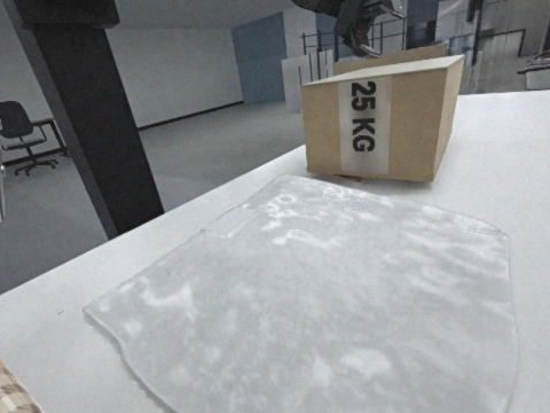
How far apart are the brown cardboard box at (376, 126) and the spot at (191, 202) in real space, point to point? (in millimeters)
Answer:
Estimated: 228 millimetres.
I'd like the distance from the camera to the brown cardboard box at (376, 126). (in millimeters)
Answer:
296 millimetres, roughly.
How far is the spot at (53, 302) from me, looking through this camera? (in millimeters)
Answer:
The camera is 203 millimetres from the spot at (53, 302).
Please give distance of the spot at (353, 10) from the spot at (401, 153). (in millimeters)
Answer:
Roughly 423 millimetres.
